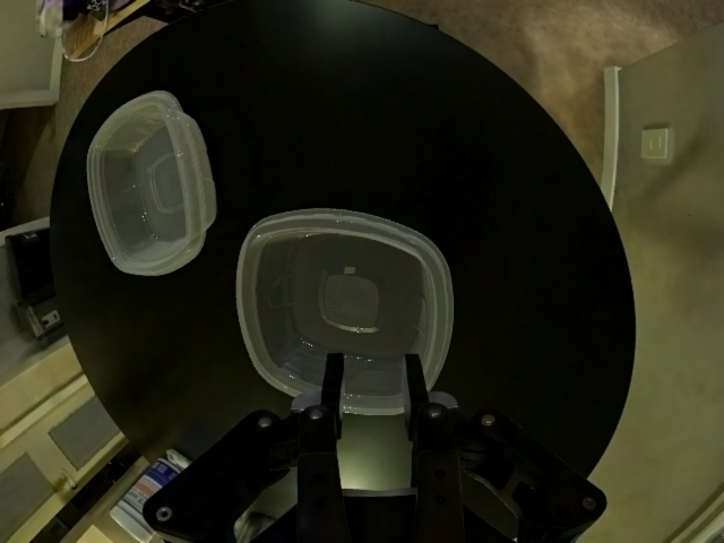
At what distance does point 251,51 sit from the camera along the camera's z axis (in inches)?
9.27

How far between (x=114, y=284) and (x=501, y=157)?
0.532 meters

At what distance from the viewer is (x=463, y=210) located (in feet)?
0.789

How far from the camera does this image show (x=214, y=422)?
430mm

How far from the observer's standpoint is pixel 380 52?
0.700 feet

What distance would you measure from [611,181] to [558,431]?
0.817m

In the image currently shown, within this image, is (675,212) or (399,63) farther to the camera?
(675,212)

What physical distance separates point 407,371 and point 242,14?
0.333 m

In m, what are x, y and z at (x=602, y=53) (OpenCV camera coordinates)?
(0.768, -0.696, 0.646)

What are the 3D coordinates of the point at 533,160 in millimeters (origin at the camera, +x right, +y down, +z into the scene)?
(132, -86, 212)

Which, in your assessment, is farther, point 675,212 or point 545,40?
point 545,40

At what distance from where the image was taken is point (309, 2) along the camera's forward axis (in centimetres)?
20.8

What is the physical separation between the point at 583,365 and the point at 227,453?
1.021 feet

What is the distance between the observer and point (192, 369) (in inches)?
15.59

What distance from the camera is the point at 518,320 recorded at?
25.7 centimetres

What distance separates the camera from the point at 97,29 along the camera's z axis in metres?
0.285

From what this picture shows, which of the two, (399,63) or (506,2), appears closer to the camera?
(399,63)
